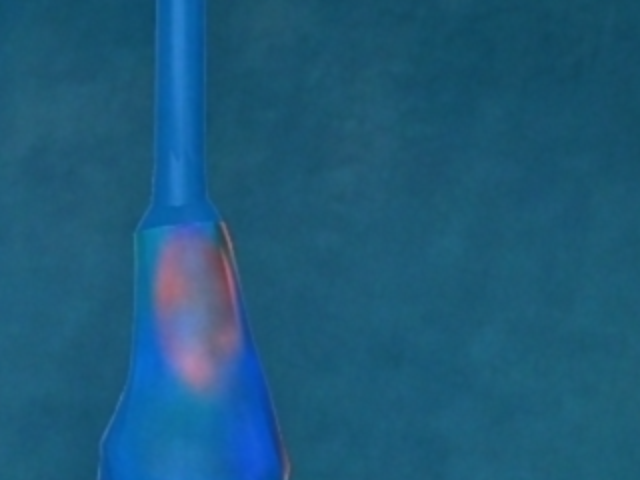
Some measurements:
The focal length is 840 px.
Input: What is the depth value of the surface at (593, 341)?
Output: 19.1 centimeters
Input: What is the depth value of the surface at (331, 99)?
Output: 19.1 centimeters
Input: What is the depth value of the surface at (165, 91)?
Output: 10.2 centimeters
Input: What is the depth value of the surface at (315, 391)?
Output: 18.4 centimeters
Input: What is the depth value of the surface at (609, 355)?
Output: 19.1 centimeters
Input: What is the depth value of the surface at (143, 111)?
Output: 18.7 centimeters
